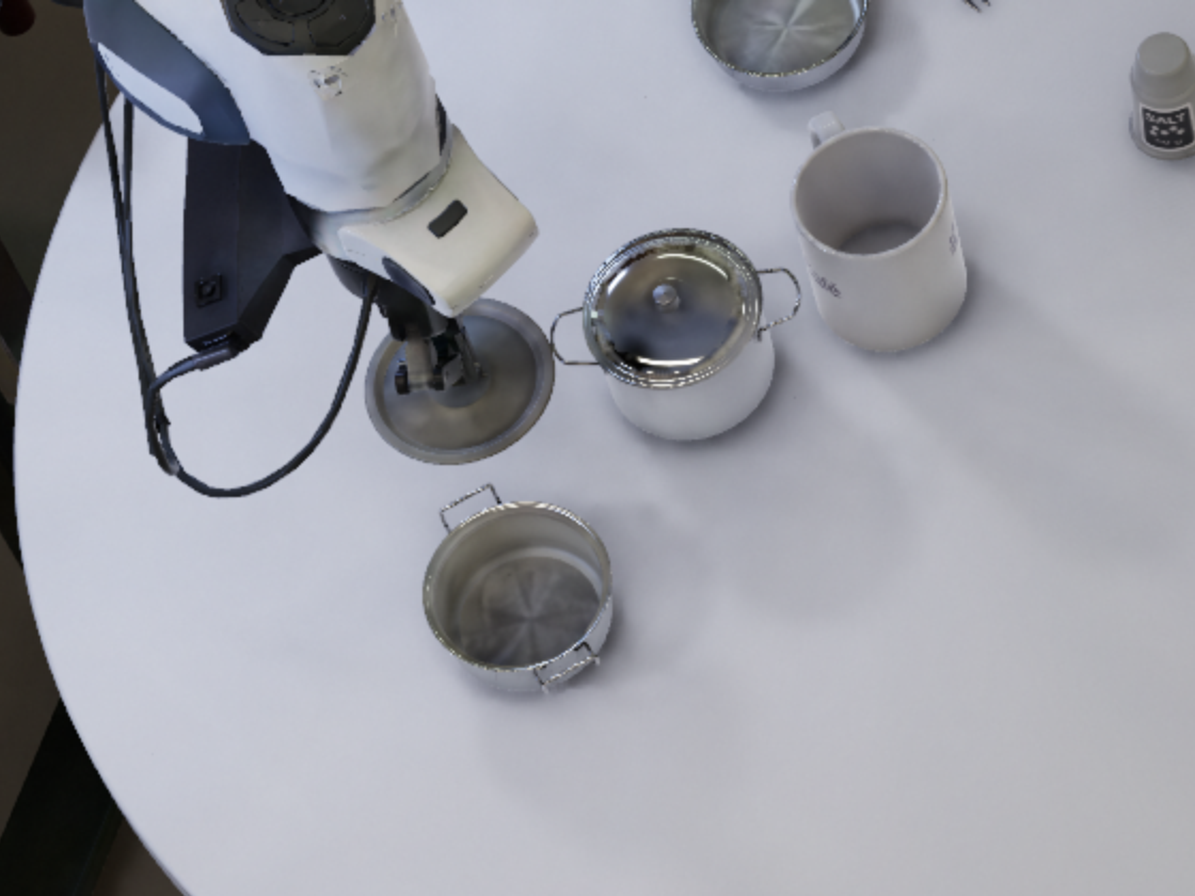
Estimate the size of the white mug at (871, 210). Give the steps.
Actual size ≈ 12.3 cm
Opposite edges: (854, 128), (901, 349)
Size in the image = √((901 - 854)² + (349 - 128)²) = 226 px
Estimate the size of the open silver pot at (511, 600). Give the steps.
Actual size ≈ 10.1 cm
Opposite edges: (497, 688), (538, 501)
Size in the image = √((538 - 497)² + (688 - 501)²) = 191 px
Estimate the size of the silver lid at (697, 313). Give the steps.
Actual size ≈ 9.4 cm
Opposite edges: (582, 313), (759, 313)
Size in the image = 759 - 582 = 177 px
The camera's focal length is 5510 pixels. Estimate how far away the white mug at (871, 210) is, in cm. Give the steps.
Distance from the camera = focal length · actual size / size in the image = 5510 · 12.3 / 226 = 299.9 cm
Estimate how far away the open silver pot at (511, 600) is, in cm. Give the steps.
Distance from the camera = focal length · actual size / size in the image = 5510 · 10.1 / 191 = 291.4 cm
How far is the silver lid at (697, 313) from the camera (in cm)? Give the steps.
Distance from the camera = focal length · actual size / size in the image = 5510 · 9.4 / 177 = 292.6 cm
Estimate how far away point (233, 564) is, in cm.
294.8
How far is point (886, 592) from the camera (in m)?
2.861
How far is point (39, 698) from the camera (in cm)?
378.7
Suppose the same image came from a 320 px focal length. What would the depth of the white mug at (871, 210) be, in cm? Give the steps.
Distance from the camera = focal length · actual size / size in the image = 320 · 12.3 / 226 = 17.4 cm
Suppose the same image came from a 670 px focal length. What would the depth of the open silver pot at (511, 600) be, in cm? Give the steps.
Distance from the camera = focal length · actual size / size in the image = 670 · 10.1 / 191 = 35.4 cm
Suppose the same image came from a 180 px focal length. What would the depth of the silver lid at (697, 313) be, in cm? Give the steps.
Distance from the camera = focal length · actual size / size in the image = 180 · 9.4 / 177 = 9.6 cm
